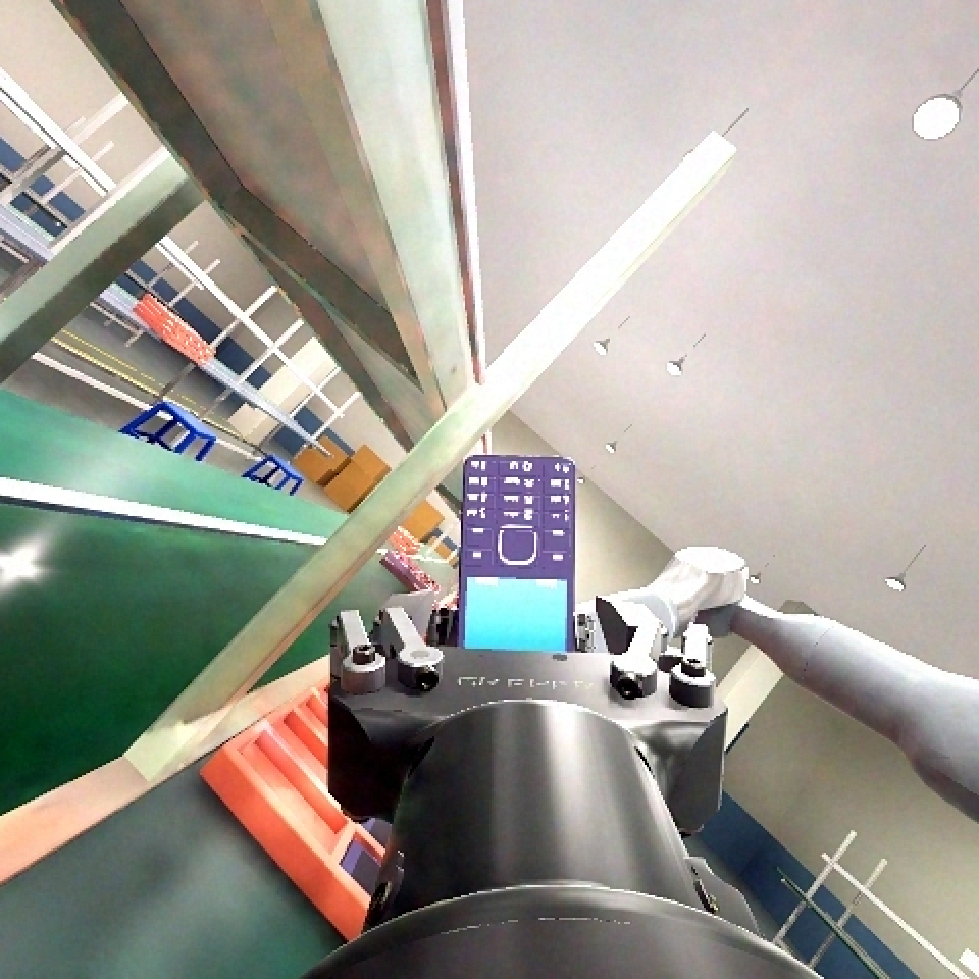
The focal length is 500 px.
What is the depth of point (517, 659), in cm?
13.4
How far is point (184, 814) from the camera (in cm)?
43.7
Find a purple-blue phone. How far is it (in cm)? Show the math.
Location: (504, 592)
Opposite edges: (458, 550), (575, 554)
Span in pixels = √((575 - 458)² + (554 - 550)²) = 117 px
Actual span ≈ 5.5 cm
Distance = focal length · actual span / span in pixels = 500 · 5.5 / 117 = 23.5 cm
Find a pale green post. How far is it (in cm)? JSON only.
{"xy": [188, 727], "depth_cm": 43.8}
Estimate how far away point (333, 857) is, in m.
0.479
